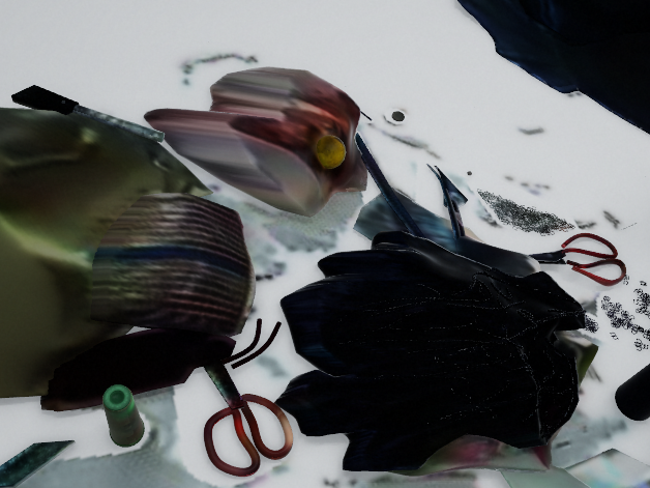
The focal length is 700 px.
The camera is separated from the dark teal flat parallelogram at x=32, y=454 by 33 in.
The z-distance from the camera to pixel x=624, y=460 is 37 in.
The direct distance between pixel x=229, y=143 and the dark teal flat parallelogram at x=32, y=454 works out to 20 in.
The estimated depth of pixel x=33, y=342 from the camera is 35 in.
